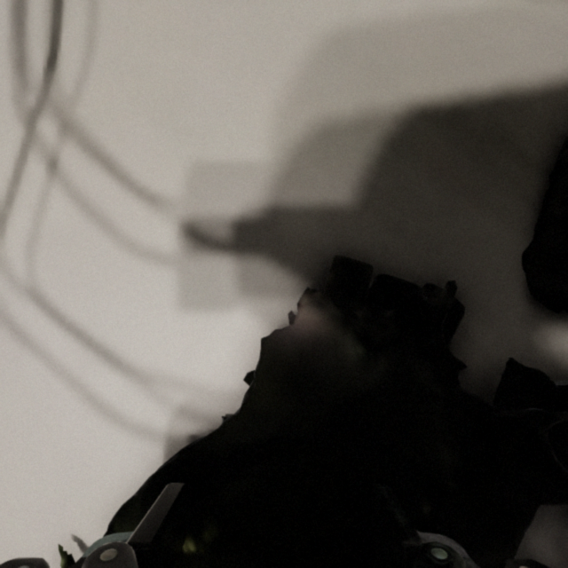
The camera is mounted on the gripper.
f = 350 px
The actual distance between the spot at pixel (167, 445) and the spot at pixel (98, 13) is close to 22.1 cm.
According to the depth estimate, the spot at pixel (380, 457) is 13.8 cm from the camera.
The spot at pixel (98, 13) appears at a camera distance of 18.1 cm.
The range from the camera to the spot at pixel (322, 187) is 17.4 cm.
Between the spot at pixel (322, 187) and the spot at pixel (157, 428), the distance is 14.0 cm.
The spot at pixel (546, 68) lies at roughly 18.1 cm from the camera.
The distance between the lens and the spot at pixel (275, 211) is 17.3 cm.
